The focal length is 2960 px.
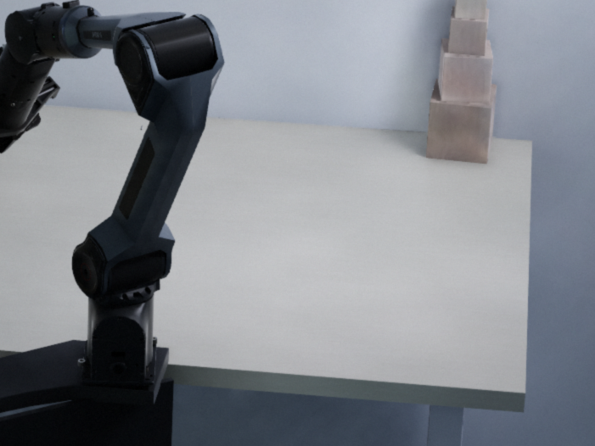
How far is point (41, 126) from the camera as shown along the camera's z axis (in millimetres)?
3909

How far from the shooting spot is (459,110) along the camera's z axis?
12.600 feet

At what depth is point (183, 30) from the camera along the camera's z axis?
3.031 metres

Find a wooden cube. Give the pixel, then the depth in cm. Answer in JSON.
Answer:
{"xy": [461, 121], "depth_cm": 384.7}

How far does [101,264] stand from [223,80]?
2.678 feet

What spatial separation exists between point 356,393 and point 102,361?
0.303m

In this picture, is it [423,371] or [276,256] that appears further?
[276,256]

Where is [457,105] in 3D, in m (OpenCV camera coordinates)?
(0.207, -0.153, 3.838)

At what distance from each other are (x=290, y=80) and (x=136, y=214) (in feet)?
2.731

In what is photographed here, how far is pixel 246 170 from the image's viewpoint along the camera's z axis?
3.813 metres

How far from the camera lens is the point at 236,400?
4.146 meters

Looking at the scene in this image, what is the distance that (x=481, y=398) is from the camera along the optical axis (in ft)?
10.875

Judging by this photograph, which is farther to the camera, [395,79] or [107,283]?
[395,79]

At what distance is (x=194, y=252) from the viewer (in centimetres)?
359.1

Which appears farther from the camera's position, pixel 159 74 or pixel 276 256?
pixel 276 256

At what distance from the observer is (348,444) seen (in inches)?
163.92

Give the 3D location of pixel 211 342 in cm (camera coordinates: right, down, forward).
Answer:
(-9.8, 13.7, 338.1)

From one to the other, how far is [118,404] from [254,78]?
79.5cm
